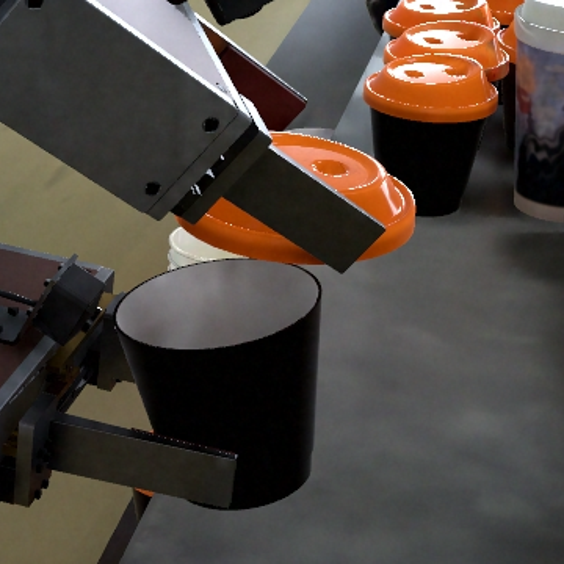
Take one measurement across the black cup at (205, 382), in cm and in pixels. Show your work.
Real size ≈ 7.0 cm
Endpoints: (135, 379), (316, 388)
Size in pixels = √((316 - 135)² + (388 - 379)²) = 181 px
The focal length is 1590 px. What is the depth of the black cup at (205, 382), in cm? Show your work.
Distance from the camera = focal length · real size / size in pixels = 1590 · 7.0 / 181 = 61.5 cm
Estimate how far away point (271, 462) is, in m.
0.62
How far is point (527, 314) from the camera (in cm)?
95.0
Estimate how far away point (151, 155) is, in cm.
47.3
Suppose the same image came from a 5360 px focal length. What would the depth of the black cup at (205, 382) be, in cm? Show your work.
Distance from the camera = focal length · real size / size in pixels = 5360 · 7.0 / 181 = 207.3 cm
